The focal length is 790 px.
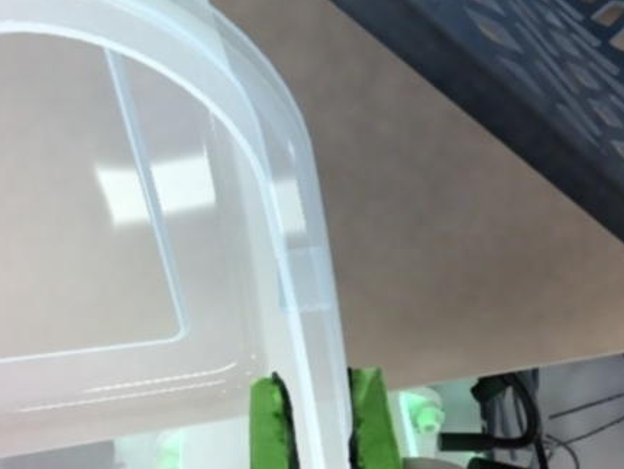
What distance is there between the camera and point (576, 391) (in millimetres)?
1685

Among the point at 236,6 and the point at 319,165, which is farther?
the point at 319,165

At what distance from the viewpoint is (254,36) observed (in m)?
0.230

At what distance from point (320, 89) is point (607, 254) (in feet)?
0.422

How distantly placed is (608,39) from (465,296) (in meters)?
0.133

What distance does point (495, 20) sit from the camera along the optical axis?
0.409ft

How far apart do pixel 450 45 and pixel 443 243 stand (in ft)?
0.632

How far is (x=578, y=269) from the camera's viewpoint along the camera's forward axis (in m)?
0.297

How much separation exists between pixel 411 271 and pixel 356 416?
0.498 ft

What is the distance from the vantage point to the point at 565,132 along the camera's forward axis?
110mm

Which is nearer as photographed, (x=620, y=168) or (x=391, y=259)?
(x=620, y=168)

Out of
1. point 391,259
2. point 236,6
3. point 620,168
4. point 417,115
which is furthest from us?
point 391,259

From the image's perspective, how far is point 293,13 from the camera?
8.94 inches

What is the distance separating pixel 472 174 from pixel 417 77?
43mm

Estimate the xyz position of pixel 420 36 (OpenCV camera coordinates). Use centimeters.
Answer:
(1.3, -2.4, 9.4)

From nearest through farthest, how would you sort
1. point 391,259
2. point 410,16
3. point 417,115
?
point 410,16
point 417,115
point 391,259

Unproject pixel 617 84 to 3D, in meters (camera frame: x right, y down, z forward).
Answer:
(0.066, -0.032, 0.172)

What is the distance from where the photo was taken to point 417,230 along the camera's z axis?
11.02 inches

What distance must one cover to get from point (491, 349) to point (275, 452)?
0.656ft

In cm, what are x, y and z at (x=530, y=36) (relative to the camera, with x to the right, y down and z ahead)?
(3.9, -3.5, 14.0)

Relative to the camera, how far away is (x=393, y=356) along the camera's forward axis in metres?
0.319

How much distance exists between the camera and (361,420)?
14.2 cm
